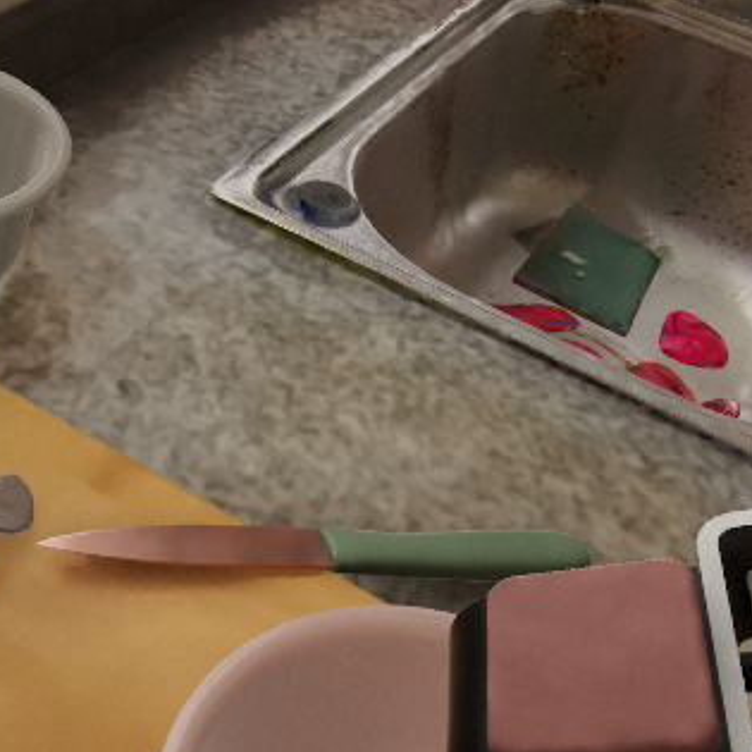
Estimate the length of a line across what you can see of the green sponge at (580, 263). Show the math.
Real size ~ 8.3 cm
Edges: (539, 243), (644, 295)
Size in pixels = sqrt((644 - 539)**2 + (295 - 243)**2) = 117 px
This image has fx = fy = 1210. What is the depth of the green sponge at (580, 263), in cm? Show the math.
Depth = focal length * real size / size in pixels = 1210 * 8.3 / 117 = 85.8 cm
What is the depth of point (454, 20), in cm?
77.1
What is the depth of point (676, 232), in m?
0.915
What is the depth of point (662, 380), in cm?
79.6
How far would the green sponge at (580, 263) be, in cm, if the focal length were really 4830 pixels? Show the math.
Depth = focal length * real size / size in pixels = 4830 * 8.3 / 117 = 342.6 cm
